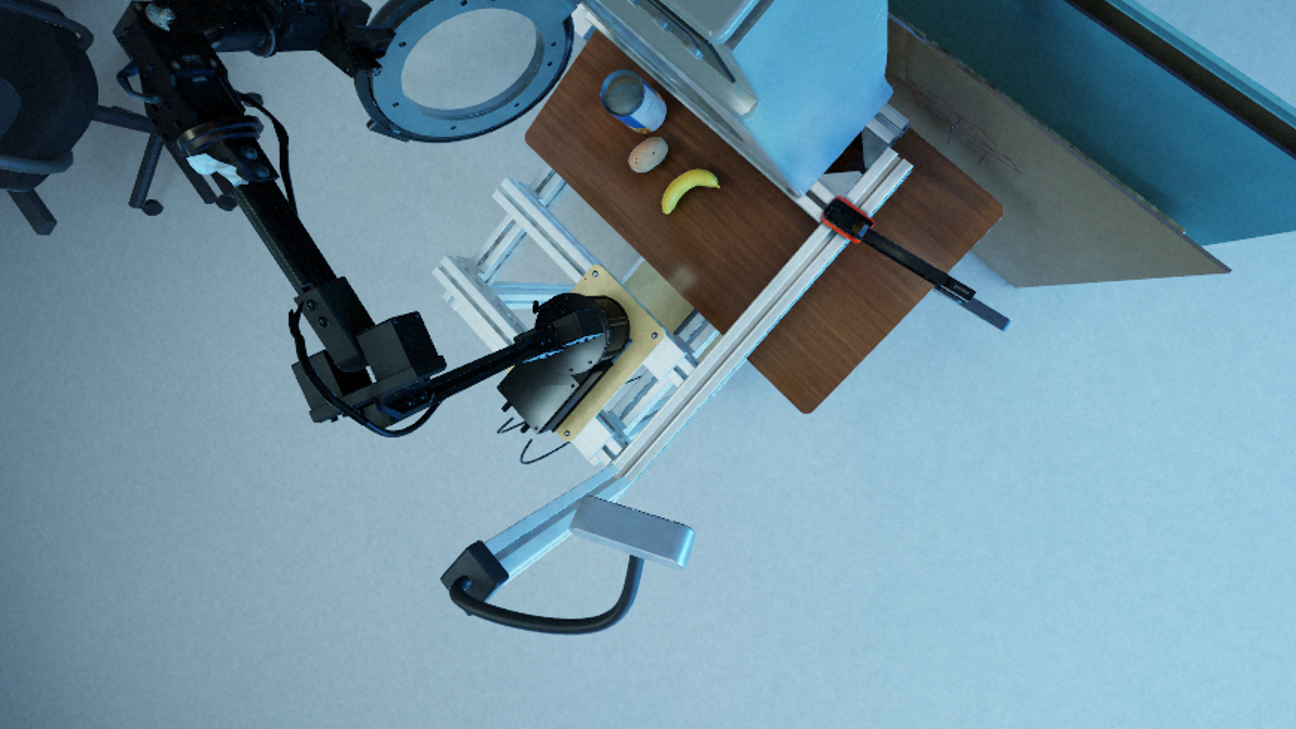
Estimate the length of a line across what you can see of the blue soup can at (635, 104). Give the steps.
Physical span ≈ 10.0 cm
Edges: (605, 78), (660, 126)
Span in the image = √((660 - 605)² + (126 - 78)²) = 73 px
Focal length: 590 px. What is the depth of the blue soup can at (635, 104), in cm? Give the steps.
Distance from the camera = focal length · physical span / span in the image = 590 · 10.0 / 73 = 80.8 cm
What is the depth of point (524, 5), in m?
0.639
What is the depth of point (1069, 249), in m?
0.822
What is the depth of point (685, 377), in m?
0.805
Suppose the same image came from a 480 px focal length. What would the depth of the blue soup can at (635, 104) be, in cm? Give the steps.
Distance from the camera = focal length · physical span / span in the image = 480 · 10.0 / 73 = 65.8 cm
